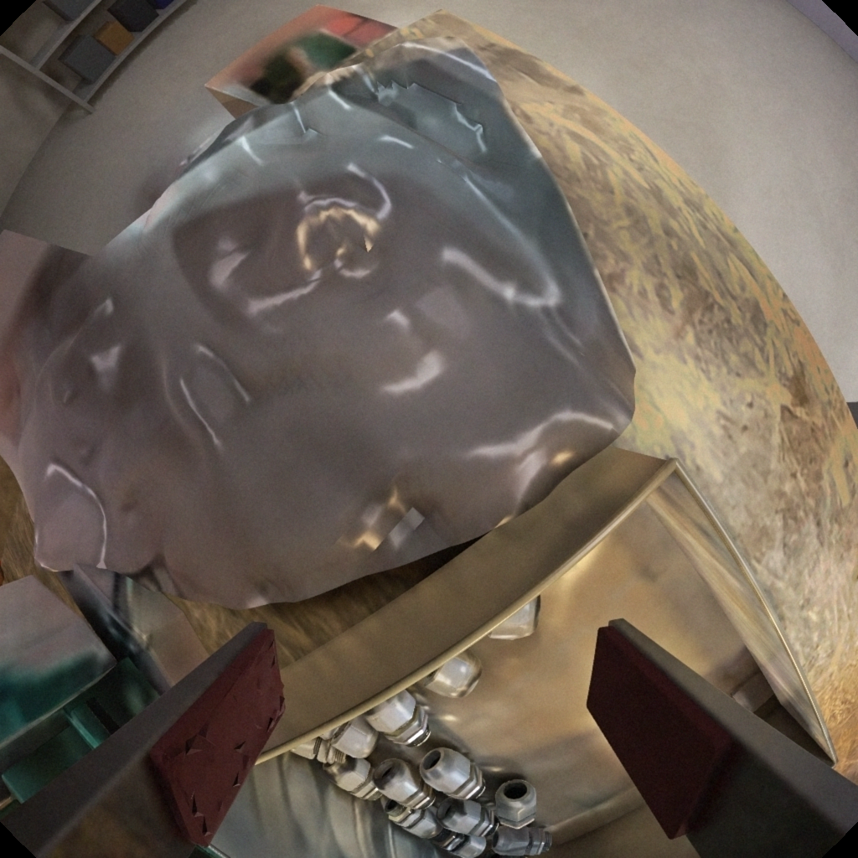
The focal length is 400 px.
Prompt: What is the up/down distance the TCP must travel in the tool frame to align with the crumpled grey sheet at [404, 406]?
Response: Up by 0.066 m.

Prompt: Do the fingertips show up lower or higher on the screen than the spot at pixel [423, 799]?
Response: Higher.

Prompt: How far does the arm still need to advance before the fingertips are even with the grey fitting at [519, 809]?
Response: 0.122 m.

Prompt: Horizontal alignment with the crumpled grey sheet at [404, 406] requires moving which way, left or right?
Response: Left.

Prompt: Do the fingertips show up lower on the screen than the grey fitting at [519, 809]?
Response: No.

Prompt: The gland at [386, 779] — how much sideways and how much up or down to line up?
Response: Left by 0.031 m; down by 0.178 m.

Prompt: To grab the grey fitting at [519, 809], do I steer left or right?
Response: Right.

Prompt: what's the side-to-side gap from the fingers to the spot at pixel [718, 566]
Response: Right by 0.128 m.

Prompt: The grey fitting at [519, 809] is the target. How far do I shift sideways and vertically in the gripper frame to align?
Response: Right by 0.060 m; down by 0.205 m.

